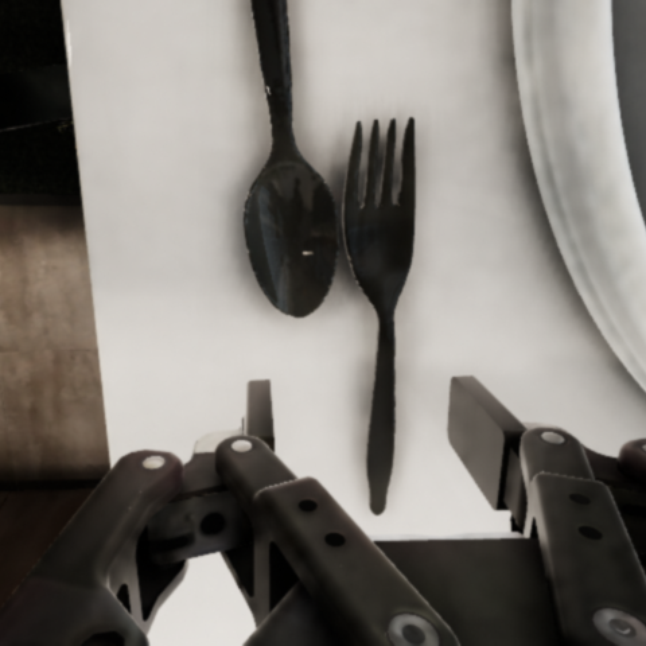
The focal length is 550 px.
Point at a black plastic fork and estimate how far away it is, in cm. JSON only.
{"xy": [388, 264], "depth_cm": 18.2}
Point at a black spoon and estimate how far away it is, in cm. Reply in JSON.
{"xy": [303, 218], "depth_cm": 18.1}
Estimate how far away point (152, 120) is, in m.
0.171
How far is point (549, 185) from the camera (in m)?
0.169
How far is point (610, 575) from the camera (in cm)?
7.5
